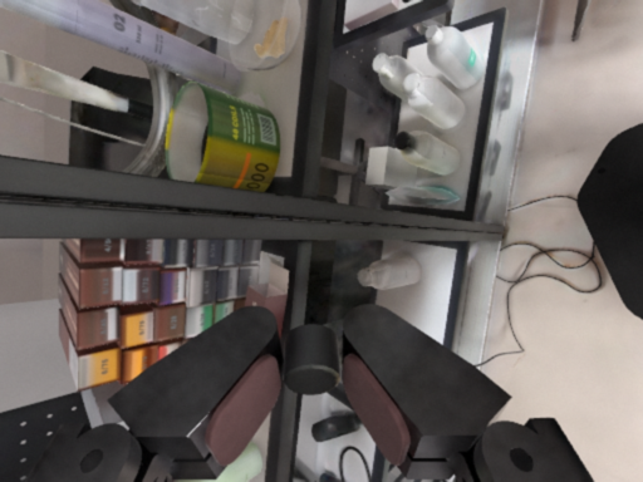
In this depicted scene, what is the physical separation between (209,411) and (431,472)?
7.0cm

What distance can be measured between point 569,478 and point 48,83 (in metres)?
0.950

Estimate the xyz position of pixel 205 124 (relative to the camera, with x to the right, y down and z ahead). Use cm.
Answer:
(-17.7, -17.7, 46.0)

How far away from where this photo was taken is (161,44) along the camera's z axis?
403 mm

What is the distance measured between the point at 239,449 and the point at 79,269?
0.290m

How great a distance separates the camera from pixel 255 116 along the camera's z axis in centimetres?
39.3

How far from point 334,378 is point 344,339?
0.018m

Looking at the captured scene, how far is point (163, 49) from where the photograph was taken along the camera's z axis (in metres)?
0.407

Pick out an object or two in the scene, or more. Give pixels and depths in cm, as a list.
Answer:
- hair dye box (136,320): 34.4 cm
- clear shallow dish (264,24): 43.1 cm
- long whitish strip (25,77): 61.5 cm

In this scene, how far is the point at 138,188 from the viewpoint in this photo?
0.831 feet

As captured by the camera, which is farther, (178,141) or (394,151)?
(394,151)

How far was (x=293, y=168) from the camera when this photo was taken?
0.397m

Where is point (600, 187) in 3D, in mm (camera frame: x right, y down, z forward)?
(683, -130, 738)

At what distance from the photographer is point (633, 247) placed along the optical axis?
69.9cm

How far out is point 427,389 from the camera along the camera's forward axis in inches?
3.46

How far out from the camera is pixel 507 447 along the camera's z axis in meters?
0.074

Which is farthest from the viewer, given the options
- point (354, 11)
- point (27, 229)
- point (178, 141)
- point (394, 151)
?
point (394, 151)

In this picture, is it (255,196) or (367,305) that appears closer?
(367,305)
